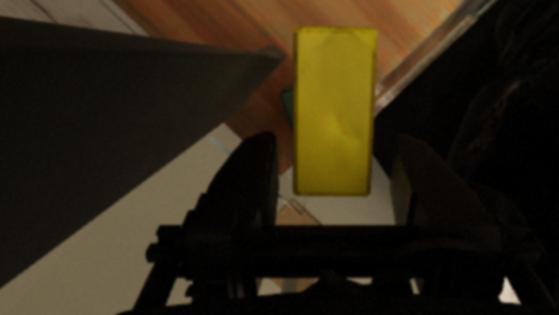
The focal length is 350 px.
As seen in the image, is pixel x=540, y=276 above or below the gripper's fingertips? Pixel x=540, y=276 appears below the gripper's fingertips in the image.
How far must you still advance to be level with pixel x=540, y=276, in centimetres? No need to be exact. 6 cm ahead.
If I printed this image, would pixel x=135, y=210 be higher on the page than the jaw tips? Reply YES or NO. NO.
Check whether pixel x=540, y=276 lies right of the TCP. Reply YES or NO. YES
